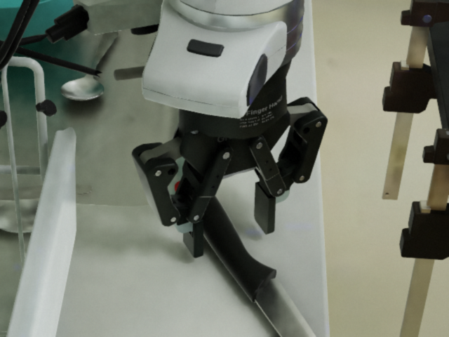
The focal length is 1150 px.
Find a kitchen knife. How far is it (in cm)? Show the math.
Position in the image: (276, 298)
Endpoints: (239, 285), (266, 265)
Size in the image = √((266 - 239)² + (285 - 265)²) = 34 px
True size ≈ 2.4 cm
Distance from the camera = focal length · true size / size in the image = 1150 · 2.4 / 34 = 81.2 cm
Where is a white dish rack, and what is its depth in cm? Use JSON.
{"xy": [32, 318], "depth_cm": 62.4}
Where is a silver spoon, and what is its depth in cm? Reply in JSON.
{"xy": [85, 89], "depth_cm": 124.7}
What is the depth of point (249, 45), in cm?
67.9
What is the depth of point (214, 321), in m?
0.806
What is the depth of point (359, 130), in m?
2.398
